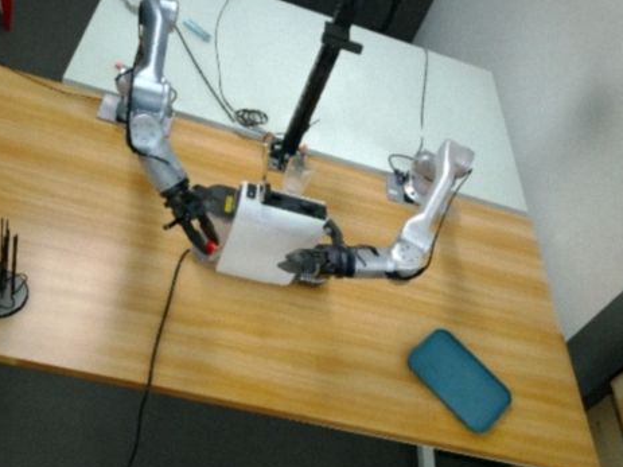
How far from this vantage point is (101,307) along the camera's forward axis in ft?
4.512

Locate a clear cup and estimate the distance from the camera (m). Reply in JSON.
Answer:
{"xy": [300, 179], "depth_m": 1.729}

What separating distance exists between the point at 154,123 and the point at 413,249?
56.5 cm

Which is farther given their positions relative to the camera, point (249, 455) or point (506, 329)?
point (249, 455)

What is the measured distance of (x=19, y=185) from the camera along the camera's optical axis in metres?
1.503

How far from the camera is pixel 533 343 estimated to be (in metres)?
1.723

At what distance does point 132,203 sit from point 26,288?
0.333 meters

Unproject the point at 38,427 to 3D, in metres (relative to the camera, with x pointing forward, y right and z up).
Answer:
(1.915, -0.769, -0.546)

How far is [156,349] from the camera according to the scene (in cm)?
133.8

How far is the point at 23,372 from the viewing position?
2.001 metres

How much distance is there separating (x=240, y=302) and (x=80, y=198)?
1.427ft

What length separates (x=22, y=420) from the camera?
75.26 inches

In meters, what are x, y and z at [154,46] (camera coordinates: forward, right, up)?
(1.258, -0.293, 0.348)

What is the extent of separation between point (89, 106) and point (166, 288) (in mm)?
583

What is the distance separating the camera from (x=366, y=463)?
2185 millimetres

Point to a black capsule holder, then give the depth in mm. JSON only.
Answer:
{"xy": [3, 295], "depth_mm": 1310}

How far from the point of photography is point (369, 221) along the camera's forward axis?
1.813 meters

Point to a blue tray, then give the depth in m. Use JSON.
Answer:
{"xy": [439, 355], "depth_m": 1.588}

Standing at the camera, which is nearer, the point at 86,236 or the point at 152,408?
the point at 86,236

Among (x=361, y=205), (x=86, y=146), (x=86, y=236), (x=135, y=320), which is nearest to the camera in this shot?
(x=135, y=320)
